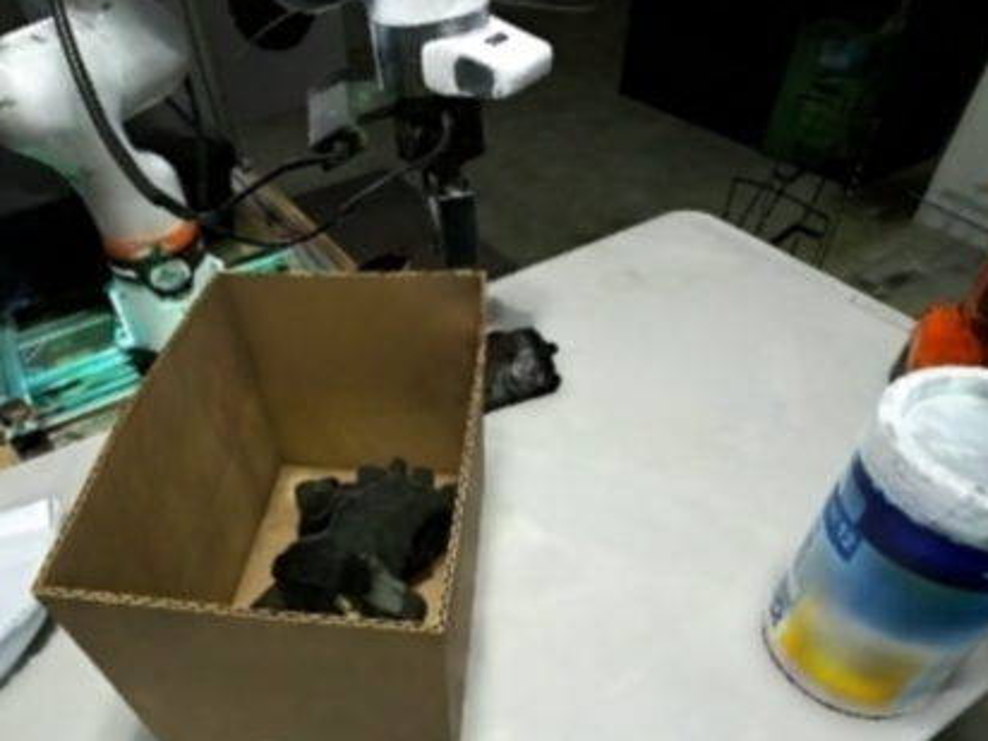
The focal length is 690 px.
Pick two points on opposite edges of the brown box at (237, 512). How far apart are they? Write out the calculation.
Real size ≈ 21.2 cm
Opposite edges: (77, 498), (479, 535)
Size in the image = √((479 - 77)² + (535 - 498)²) = 404 px
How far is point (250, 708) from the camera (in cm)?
37.2
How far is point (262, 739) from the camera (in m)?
0.41
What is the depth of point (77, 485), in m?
0.65
